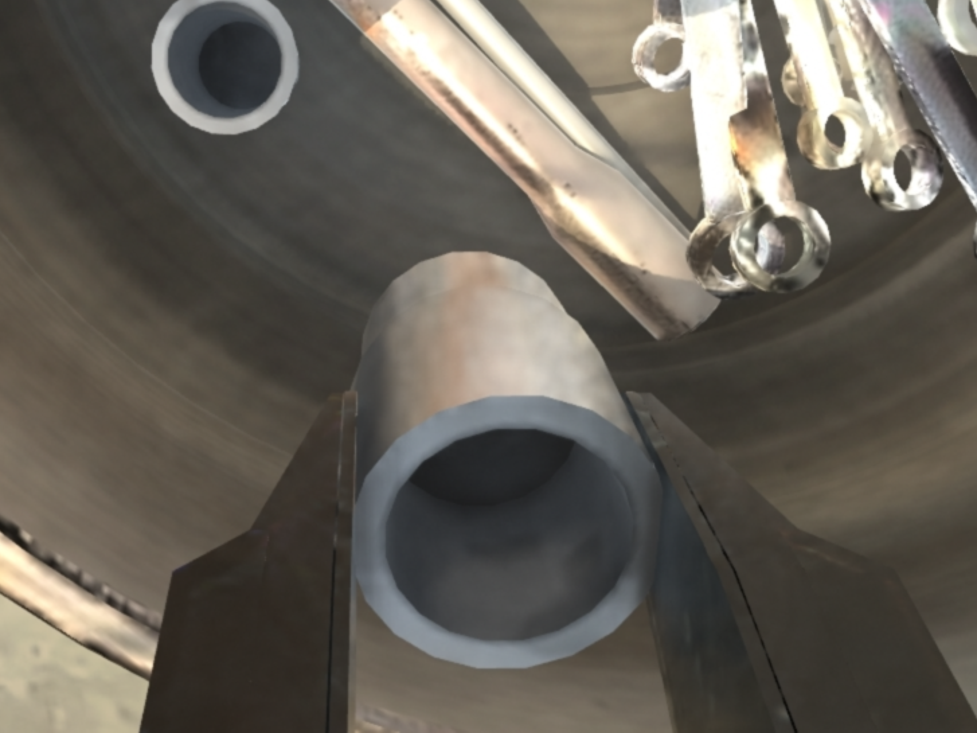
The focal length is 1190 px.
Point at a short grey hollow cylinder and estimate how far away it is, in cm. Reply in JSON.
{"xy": [500, 476], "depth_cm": 12.3}
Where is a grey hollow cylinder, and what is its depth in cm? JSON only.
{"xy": [213, 31], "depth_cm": 27.5}
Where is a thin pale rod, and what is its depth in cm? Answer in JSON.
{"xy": [460, 0], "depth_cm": 27.9}
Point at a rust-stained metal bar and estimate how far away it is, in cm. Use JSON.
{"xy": [665, 285], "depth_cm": 29.2}
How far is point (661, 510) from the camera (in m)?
0.10
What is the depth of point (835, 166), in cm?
27.0
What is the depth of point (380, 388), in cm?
10.8
